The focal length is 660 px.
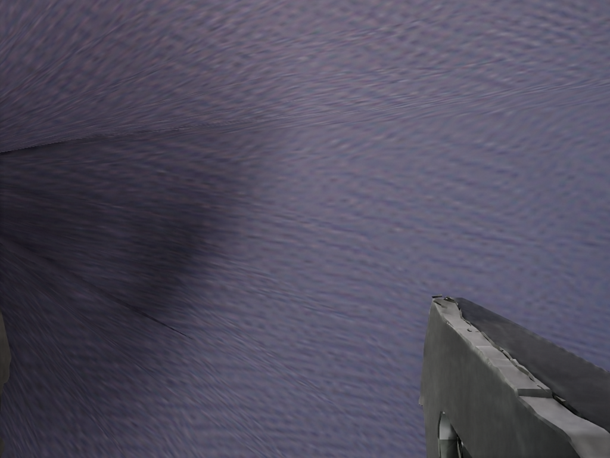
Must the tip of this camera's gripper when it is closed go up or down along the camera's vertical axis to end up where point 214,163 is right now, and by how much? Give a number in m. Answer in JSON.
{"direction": "up", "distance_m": 0.027}

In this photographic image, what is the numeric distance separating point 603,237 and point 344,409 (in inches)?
2.65

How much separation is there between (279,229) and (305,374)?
0.032 metres

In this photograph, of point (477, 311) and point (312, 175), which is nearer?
point (477, 311)

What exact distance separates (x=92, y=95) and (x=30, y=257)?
0.034 m

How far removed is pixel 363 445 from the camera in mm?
145

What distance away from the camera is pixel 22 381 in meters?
0.129

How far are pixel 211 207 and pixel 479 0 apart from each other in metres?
0.068

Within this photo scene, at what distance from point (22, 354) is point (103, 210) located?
32 mm

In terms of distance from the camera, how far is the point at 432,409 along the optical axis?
0.072 m

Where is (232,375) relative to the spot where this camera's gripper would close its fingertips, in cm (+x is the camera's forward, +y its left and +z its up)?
(6.0, 0.4, -1.7)

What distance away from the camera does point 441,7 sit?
131mm

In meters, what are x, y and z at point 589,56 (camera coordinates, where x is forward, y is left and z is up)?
(0.133, -0.058, 0.035)

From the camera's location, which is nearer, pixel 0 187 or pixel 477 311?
pixel 477 311

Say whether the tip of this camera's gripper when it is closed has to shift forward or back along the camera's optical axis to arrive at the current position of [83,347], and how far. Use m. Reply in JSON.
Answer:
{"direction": "forward", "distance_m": 0.053}

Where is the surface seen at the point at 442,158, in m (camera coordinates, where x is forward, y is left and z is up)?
(0.137, -0.029, 0.015)

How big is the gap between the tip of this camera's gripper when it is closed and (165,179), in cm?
6.4

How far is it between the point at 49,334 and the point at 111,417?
21 millimetres

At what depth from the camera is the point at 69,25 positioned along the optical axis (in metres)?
0.132

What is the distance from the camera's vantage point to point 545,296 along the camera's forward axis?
0.143 m

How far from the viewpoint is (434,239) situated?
0.140 meters

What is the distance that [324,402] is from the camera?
14.2 centimetres

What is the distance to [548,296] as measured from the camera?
0.143m

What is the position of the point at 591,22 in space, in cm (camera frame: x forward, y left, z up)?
(13.2, -5.8, 4.2)
